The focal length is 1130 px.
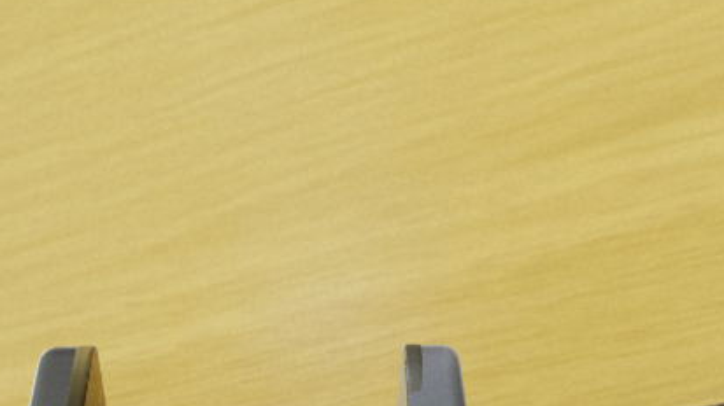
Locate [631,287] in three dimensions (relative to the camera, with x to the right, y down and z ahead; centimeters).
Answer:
(6.6, 2.1, 28.3)

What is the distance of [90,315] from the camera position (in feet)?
0.914

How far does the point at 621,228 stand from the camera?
269 mm

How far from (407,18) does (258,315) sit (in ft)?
0.303

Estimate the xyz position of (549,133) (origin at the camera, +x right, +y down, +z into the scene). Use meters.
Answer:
(0.041, -0.015, 0.249)

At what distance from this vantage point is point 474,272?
0.905ft

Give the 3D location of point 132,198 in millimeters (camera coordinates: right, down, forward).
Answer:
(-52, -1, 254)

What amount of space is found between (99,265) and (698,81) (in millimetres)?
142

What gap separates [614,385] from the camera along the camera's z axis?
0.308 metres

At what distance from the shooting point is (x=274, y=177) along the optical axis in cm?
25.2

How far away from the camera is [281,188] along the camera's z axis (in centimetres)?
25.4

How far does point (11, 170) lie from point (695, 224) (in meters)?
0.158

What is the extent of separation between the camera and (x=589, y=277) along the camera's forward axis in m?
0.279

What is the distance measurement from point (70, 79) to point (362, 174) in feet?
0.220

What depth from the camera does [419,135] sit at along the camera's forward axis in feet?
0.810

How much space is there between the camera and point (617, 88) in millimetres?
242
